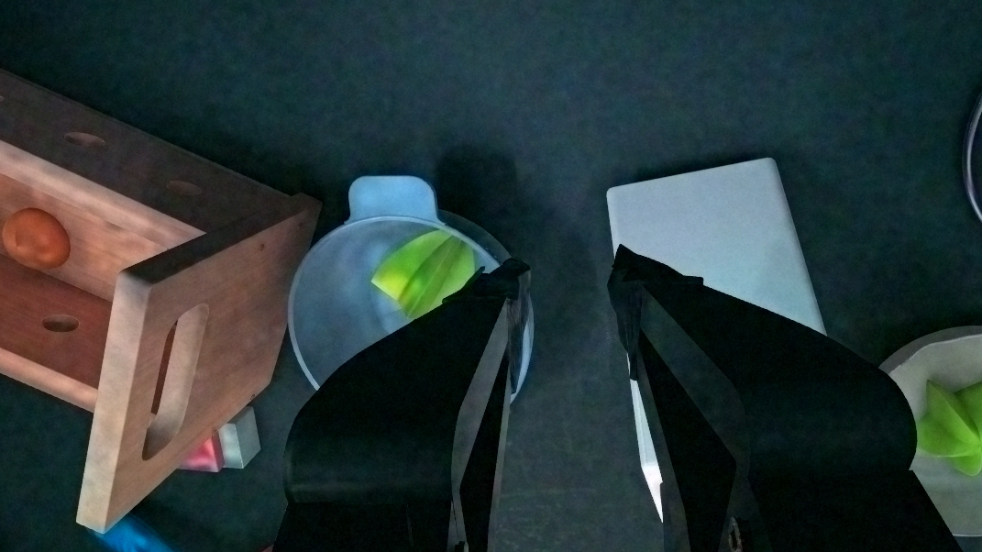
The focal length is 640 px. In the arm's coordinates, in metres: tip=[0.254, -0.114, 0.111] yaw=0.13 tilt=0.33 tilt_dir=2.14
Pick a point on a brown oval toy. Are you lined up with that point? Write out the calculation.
Brown oval toy: pixel (27, 243)
Where the gripper would land: (604, 144)
Error right in the picture ≈ -0.312 m
Error up in the picture ≈ -0.048 m
Picture right, in the arm's axes = (cos(yaw), sin(yaw)) = (cos(0.13), sin(0.13)) = (0.992, 0.130)
Picture up, in the arm's axes = (-sin(yaw), cos(yaw)) = (-0.130, 0.992)
Move = error right × picture right + error up × picture up = -0.312 × (0.992, 0.130) + (-0.048) × (-0.130, 0.992) = (-0.303, -0.088) m
Target = tip + move = (0.254, -0.114) + (-0.303, -0.088) = (-0.049, -0.202) m
Distance to move = √((-0.303)² + (-0.088)²) = 0.316 m
Lined up (within 0.02 m)? 0.316 ≥ 0.02, so no
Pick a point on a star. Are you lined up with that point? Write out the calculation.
Star: pixel (948, 426)
Where the gripper would land: (604, 144)
Error right in the picture ≈ 0.173 m
Error up in the picture ≈ -0.139 m
Picture right, in the arm's axes = (cos(yaw), sin(yaw)) = (cos(0.13), sin(0.13)) = (0.992, 0.130)
Picture up, in the arm's axes = (-sin(yaw), cos(yaw)) = (-0.130, 0.992)
Move = error right × picture right + error up × picture up = 0.173 × (0.992, 0.130) + (-0.139) × (-0.130, 0.992) = (0.190, -0.115) m
Target = tip + move = (0.254, -0.114) + (0.190, -0.115) = (0.444, -0.229) m
Distance to move = √(0.190² + (-0.115)²) = 0.222 m
Lined up (within 0.02 m)? 0.222 ≥ 0.02, so no
